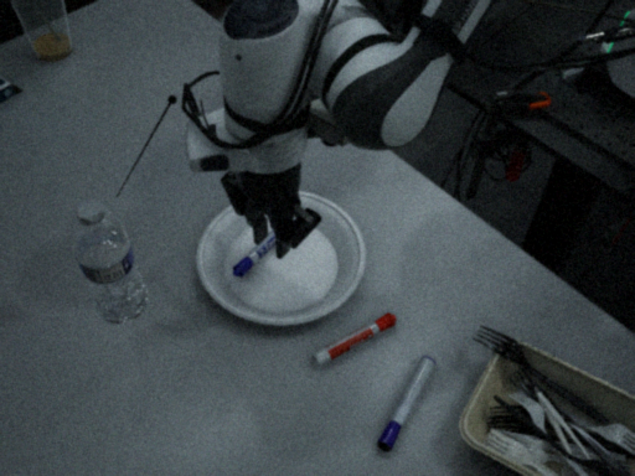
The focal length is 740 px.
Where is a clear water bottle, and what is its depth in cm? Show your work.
Location: (120, 294)
Endpoints: (85, 276), (133, 259)
Size in the image = sqrt((133 - 85)^2 + (276 - 259)^2) = 51 px
Real size: about 5.8 cm
Distance from the camera = focal length * real size / size in the image = 740 * 5.8 / 51 = 84.2 cm
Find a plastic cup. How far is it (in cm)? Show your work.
Location: (36, 17)
Endpoints: (25, 32), (68, 24)
Size in the image = sqrt((68 - 25)^2 + (32 - 24)^2) = 44 px
Real size: about 6.8 cm
Distance from the camera = focal length * real size / size in the image = 740 * 6.8 / 44 = 114.4 cm
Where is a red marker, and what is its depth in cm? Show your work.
Location: (365, 332)
Endpoints: (313, 361), (378, 326)
Size in the image = sqrt((378 - 313)^2 + (361 - 326)^2) = 74 px
Real size: about 9.2 cm
Distance from the camera = focal length * real size / size in the image = 740 * 9.2 / 74 = 92.0 cm
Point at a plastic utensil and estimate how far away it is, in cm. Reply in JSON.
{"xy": [595, 449], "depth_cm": 84.0}
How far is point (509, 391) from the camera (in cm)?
89.7
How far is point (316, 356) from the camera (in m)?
0.904
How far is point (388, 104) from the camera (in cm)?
67.5
